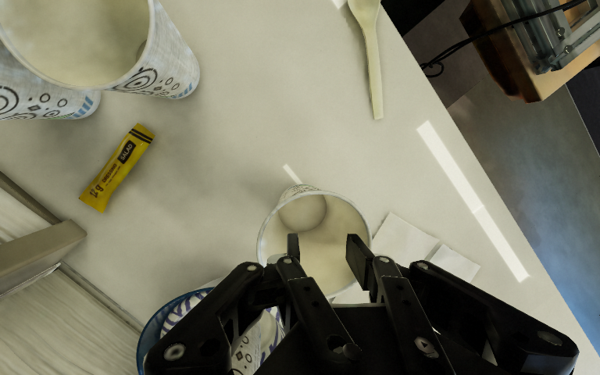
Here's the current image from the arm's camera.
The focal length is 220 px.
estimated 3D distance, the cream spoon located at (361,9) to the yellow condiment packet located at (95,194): 35 cm
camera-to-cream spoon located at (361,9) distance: 24 cm
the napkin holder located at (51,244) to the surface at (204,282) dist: 16 cm
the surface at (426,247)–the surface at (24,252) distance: 43 cm
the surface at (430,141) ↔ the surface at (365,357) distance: 27 cm
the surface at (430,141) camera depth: 28 cm
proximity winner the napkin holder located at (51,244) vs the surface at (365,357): The surface at (365,357)
